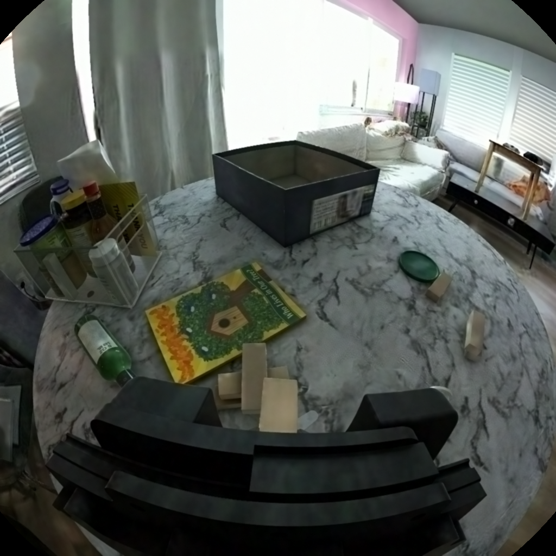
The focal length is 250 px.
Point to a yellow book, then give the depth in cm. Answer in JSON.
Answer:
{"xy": [229, 309], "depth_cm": 34.1}

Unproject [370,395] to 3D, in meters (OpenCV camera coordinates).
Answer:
(0.019, 0.024, 0.045)

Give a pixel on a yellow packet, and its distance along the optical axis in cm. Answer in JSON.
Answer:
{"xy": [130, 199], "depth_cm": 35.2}

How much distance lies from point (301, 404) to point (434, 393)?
0.791 feet

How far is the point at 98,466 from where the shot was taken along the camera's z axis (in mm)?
27

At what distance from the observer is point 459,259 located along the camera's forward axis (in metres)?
0.450

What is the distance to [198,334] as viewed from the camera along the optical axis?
310mm

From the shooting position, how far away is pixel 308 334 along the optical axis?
1.062 feet

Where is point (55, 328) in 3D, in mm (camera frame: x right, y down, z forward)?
(-383, 88, 305)

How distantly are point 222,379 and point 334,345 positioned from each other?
0.487 feet

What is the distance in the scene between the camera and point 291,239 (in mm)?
455

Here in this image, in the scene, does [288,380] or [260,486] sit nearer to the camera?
[260,486]

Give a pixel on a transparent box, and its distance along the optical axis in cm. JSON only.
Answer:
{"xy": [104, 269], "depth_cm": 28.4}

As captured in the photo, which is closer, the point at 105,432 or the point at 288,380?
the point at 105,432

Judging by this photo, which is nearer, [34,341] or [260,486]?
[260,486]

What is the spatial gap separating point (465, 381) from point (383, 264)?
0.824ft

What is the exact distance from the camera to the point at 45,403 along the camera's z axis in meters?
0.212

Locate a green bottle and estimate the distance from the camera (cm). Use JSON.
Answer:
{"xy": [94, 348], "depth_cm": 24.0}

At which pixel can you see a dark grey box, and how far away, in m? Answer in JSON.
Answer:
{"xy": [333, 192], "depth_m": 0.443}

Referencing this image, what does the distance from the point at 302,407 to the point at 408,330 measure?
0.624ft

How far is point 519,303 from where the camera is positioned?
0.351 m

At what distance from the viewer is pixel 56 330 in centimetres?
30.2
